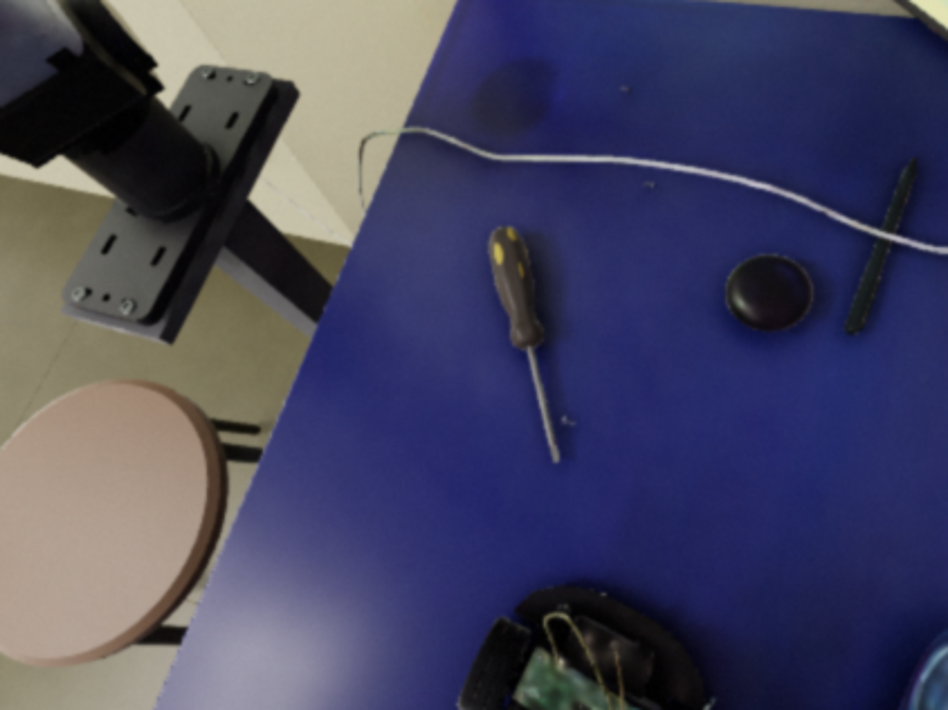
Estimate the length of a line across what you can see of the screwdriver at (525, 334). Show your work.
Physical size ~ 14.2 cm
Edges: (502, 227), (554, 460)
Size in pixels = sqrt((554 - 502)**2 + (460 - 227)**2) = 239 px
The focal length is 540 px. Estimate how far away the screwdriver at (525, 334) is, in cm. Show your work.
Depth = focal length * physical size / size in pixels = 540 * 14.2 / 239 = 32.1 cm
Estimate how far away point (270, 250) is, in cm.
44.6
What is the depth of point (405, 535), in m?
0.30
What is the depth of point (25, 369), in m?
1.26
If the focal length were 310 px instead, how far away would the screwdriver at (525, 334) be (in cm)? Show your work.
Depth = focal length * physical size / size in pixels = 310 * 14.2 / 239 = 18.4 cm
